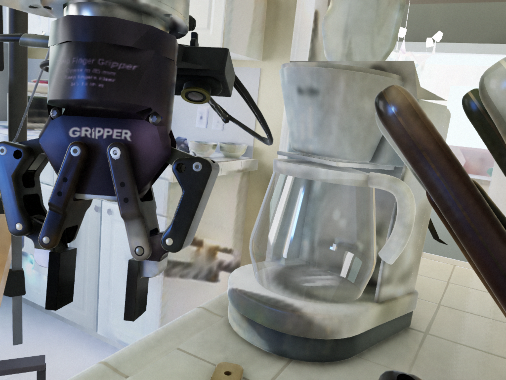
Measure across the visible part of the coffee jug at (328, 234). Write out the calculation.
Physical size ≈ 16.4 cm
Opposite edges: (256, 221), (403, 248)
Apparent size = √((403 - 256)² + (248 - 221)²) = 149 px
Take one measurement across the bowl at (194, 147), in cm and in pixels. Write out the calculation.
Physical size ≈ 11.7 cm
Opposite edges: (190, 148), (215, 148)
Apparent size = 215 - 190 = 25 px
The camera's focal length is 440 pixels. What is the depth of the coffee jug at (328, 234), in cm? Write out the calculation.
Depth = focal length · physical size / apparent size = 440 · 16.4 / 149 = 48.4 cm
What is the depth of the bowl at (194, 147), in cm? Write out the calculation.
Depth = focal length · physical size / apparent size = 440 · 11.7 / 25 = 205.9 cm
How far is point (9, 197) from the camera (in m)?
0.271
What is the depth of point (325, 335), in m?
0.459
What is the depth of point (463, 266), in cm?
84.1
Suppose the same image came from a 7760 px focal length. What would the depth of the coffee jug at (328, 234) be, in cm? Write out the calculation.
Depth = focal length · physical size / apparent size = 7760 · 16.4 / 149 = 854.1 cm
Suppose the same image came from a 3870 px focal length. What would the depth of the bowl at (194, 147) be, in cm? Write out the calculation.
Depth = focal length · physical size / apparent size = 3870 · 11.7 / 25 = 1811.2 cm
